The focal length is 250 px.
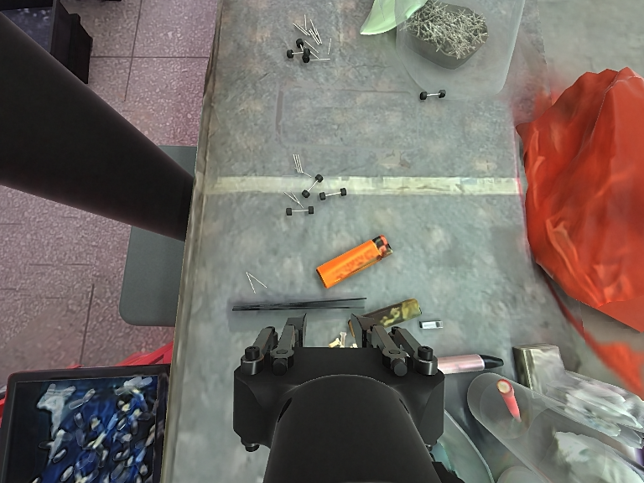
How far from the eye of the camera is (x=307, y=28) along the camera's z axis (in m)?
0.323

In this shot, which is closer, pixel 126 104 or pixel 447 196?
pixel 447 196

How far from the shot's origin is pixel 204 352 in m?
0.255

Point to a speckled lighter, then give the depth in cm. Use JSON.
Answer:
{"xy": [397, 317], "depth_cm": 25.4}

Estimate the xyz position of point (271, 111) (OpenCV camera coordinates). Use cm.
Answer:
(-6.1, -15.7, 30.0)

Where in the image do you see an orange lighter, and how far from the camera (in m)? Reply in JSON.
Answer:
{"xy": [351, 267], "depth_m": 0.261}

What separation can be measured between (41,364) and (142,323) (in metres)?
0.645

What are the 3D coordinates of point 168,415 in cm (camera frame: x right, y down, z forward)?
(-15.1, 17.1, 24.6)

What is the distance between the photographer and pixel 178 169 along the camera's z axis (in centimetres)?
40.1

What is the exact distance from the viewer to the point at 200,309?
0.263 meters

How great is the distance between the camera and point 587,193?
0.781ft

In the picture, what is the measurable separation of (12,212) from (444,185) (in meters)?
1.638

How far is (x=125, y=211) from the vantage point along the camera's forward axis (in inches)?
13.20

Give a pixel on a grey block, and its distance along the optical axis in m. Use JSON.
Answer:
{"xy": [531, 376], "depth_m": 0.241}

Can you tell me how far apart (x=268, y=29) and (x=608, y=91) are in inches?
14.34

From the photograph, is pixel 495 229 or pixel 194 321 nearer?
pixel 194 321

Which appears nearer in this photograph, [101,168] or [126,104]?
[101,168]

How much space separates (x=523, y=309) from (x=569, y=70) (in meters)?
0.310

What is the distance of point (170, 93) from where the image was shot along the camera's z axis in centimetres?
113.9

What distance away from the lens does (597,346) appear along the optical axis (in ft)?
0.860
